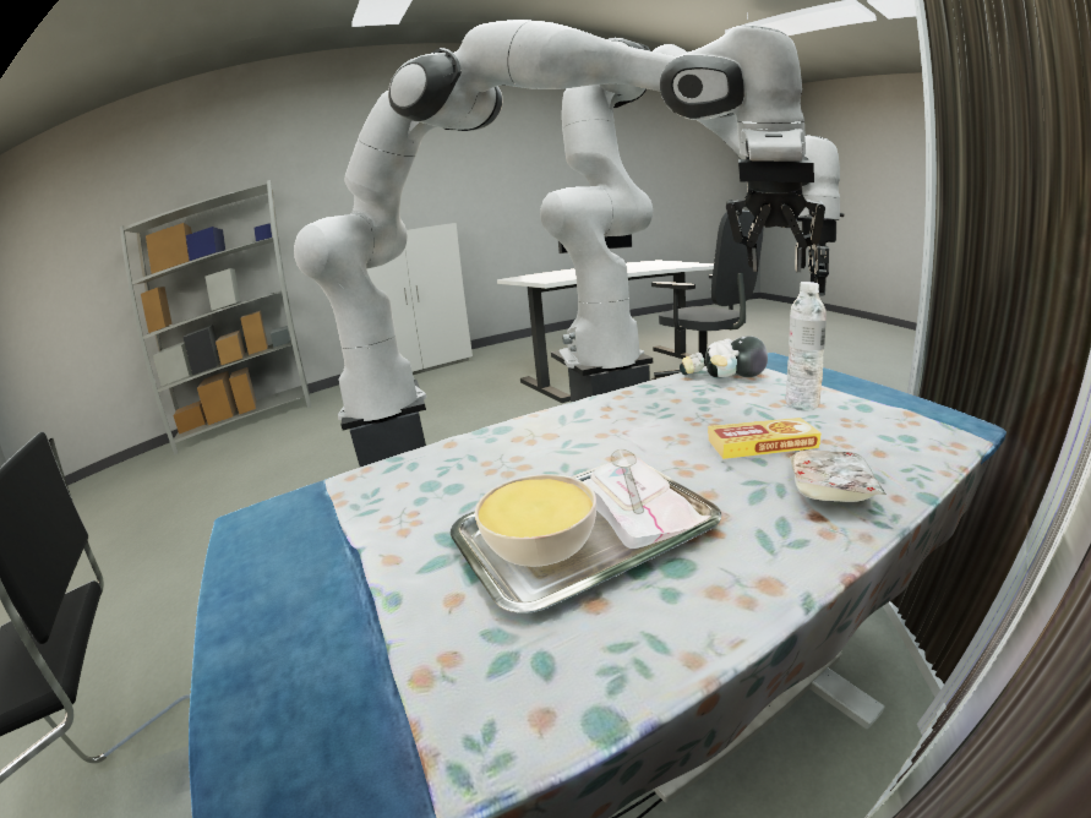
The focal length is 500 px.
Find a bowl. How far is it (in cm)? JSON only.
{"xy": [558, 525], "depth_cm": 45.5}
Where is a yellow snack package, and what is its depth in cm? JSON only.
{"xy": [801, 432], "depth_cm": 66.5}
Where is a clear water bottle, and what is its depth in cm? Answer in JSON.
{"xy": [803, 342], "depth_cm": 74.3}
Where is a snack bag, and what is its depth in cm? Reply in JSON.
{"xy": [832, 478], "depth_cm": 53.0}
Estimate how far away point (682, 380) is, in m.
0.961
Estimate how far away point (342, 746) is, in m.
0.289
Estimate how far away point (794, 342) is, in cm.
75.7
